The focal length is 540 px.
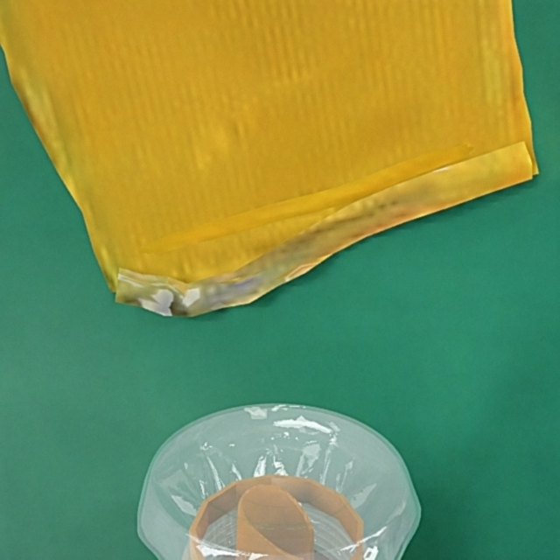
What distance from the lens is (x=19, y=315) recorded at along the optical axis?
0.502 feet

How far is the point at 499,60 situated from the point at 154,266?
0.342ft

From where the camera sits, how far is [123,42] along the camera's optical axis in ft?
0.442

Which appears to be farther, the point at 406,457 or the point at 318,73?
the point at 406,457

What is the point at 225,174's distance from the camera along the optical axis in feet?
0.471

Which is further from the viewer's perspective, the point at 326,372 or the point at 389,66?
the point at 326,372

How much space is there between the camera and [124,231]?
147 mm

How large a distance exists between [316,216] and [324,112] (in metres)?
0.027

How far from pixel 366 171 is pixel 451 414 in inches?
3.06

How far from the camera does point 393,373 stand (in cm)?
16.0

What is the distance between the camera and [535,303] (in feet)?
0.509

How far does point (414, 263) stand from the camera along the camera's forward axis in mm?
151

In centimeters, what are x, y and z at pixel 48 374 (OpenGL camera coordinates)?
(-6.7, -2.7, -15.8)

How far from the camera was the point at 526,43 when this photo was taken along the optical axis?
0.137m

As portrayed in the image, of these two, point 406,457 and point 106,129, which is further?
point 406,457

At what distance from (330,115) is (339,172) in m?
0.015

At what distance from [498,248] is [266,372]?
7.4cm

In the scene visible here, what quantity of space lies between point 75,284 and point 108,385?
0.103ft

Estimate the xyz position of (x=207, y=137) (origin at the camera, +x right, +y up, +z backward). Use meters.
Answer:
(-0.019, 0.037, -0.141)

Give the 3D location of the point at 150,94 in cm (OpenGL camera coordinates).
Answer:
(-3.3, 4.7, -13.8)

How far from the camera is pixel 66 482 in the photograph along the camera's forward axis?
0.549 feet
